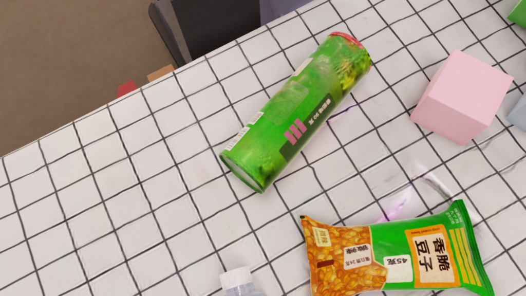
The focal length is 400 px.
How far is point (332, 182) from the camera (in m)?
0.480
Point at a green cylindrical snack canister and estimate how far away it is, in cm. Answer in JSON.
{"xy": [308, 105], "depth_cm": 44.3}
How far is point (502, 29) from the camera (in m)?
0.540
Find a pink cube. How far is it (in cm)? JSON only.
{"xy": [464, 80], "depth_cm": 44.2}
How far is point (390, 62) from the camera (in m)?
0.527
